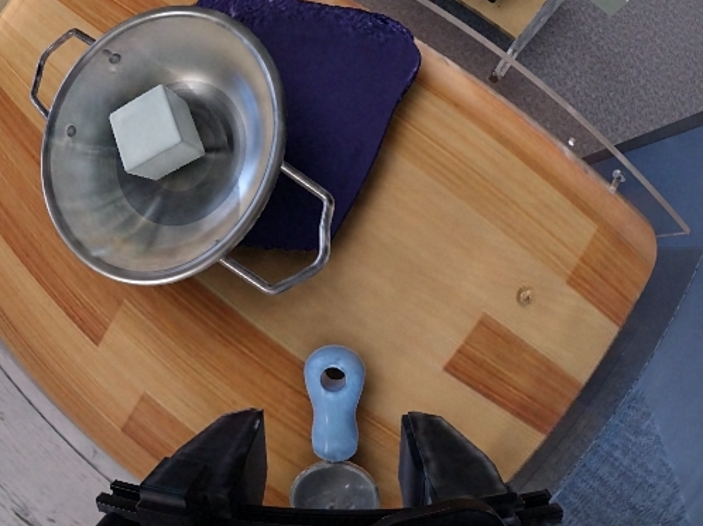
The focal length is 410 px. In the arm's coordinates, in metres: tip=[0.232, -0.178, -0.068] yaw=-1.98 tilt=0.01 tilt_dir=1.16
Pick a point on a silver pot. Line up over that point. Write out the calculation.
Silver pot: at (177, 208)
Where the gripper would land: (337, 407)
Offset right in the picture ≈ -0.064 m
Offset up in the picture ≈ 0.074 m
Picture right, in the arm's axes = (cos(yaw), sin(yaw)) = (cos(-1.98), sin(-1.98)) = (-0.398, -0.917)
Picture up, in the arm's axes = (-sin(yaw), cos(yaw)) = (0.917, -0.398)
Move = offset right * picture right + offset up * picture up = -0.064 * (-0.398, -0.917) + 0.074 * (0.917, -0.398) = (0.093, 0.029) m
Goal = tip + move = (0.232, -0.178) + (0.093, 0.029) = (0.325, -0.149) m
Length of the move = sqrt(0.093^2 + 0.029^2) = 0.097 m
Lined up before moving (within 0.02 m)? 0.097 >= 0.02, so no
